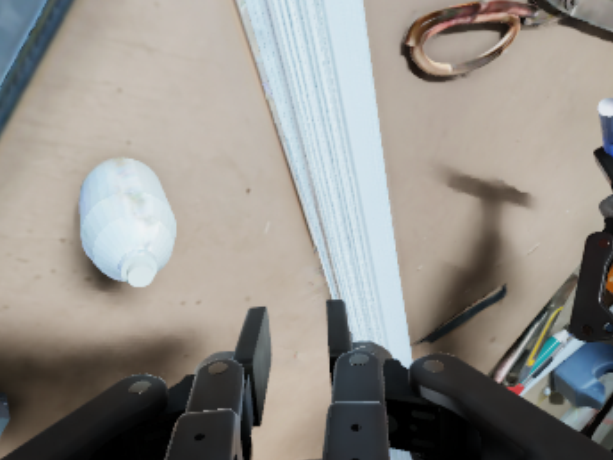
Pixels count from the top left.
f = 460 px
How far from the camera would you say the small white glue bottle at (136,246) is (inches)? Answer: I'd estimate 6.8 in.
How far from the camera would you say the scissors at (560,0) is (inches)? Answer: I'd estimate 10.5 in.
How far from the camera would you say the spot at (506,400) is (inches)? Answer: I'd estimate 3.8 in.
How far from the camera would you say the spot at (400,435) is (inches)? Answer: I'd estimate 4.4 in.
